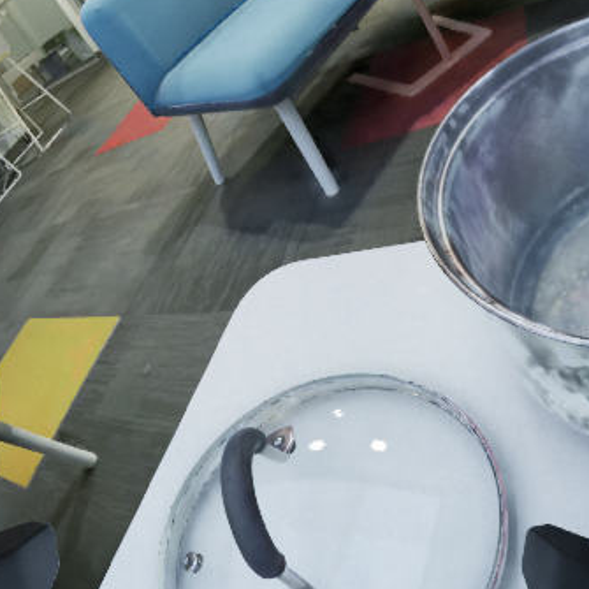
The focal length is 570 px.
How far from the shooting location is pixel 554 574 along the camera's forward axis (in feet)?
0.267

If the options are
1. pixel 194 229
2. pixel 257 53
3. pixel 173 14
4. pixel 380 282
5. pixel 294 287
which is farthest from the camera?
pixel 194 229

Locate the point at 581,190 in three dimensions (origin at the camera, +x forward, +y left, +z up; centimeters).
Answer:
(27.1, -15.1, 4.9)

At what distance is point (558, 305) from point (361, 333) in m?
0.110

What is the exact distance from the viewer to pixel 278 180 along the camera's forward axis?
1.770 metres

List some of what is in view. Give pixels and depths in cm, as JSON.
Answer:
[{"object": "glass pot lid", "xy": [294, 535], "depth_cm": 21.9}]

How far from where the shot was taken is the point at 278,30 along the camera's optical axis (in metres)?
1.350

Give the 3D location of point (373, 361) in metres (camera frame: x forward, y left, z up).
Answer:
(0.298, -0.041, -0.036)

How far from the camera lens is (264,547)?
185mm

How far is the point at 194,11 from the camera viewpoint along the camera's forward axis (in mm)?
1647

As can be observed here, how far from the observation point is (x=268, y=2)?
1.596 metres

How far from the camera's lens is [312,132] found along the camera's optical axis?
1864mm

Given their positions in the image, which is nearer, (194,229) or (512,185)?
(512,185)

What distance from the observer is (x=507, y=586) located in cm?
19.0

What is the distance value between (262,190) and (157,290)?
0.457 metres

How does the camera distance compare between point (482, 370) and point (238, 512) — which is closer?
point (238, 512)

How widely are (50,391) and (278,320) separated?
4.970 ft

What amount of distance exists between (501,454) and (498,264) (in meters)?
0.088
